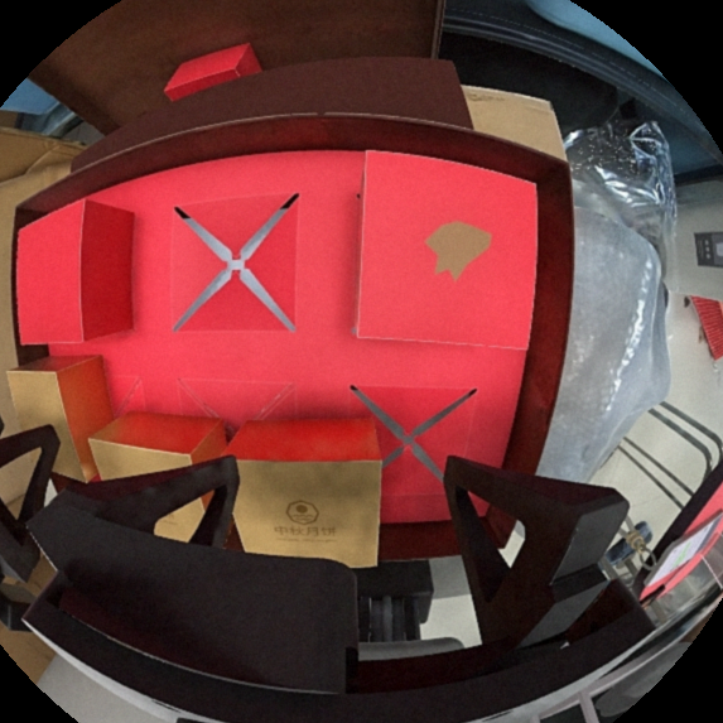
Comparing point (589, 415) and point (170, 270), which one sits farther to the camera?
point (589, 415)

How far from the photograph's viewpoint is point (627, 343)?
0.200 metres

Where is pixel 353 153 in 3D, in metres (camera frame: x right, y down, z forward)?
(-0.003, -0.121, 0.146)

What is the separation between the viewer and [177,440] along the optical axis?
142 mm

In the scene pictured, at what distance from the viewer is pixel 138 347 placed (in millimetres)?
164

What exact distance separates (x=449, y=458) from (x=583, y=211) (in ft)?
0.704

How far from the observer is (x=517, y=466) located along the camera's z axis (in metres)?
0.180

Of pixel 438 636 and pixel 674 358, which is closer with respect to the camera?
pixel 674 358

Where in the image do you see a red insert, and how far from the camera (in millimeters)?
(260, 350), 170 millimeters

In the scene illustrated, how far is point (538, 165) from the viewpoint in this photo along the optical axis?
132 millimetres

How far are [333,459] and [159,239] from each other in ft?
0.555

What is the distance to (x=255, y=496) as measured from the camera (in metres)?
0.137

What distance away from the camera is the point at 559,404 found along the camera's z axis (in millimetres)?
283

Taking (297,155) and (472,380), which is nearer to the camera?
(297,155)

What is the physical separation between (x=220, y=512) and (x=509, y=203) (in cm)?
17.4

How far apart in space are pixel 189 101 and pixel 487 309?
258mm

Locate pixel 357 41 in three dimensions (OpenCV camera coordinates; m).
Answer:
(0.003, -0.296, 0.165)

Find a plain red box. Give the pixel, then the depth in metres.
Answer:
(88, 273), 0.112 metres

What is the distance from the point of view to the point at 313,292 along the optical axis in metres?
0.164
